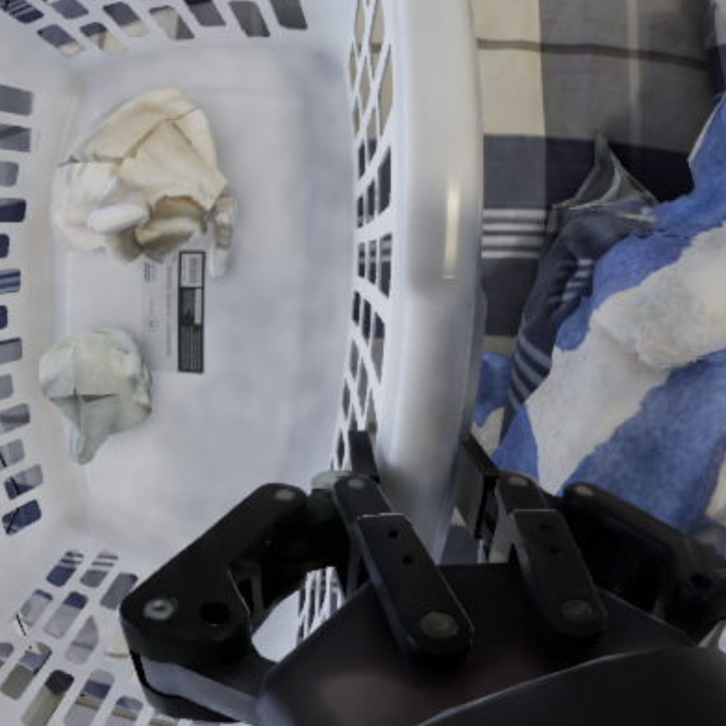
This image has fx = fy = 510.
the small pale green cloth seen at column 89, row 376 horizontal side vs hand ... left
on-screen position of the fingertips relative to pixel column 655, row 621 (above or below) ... above
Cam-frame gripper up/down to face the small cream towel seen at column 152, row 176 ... up
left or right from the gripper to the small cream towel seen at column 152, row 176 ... left
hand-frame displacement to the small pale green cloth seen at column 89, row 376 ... left by 21.3 cm, then down by 2.6 cm, then forward by 20.5 cm
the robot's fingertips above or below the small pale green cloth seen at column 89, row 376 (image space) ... below
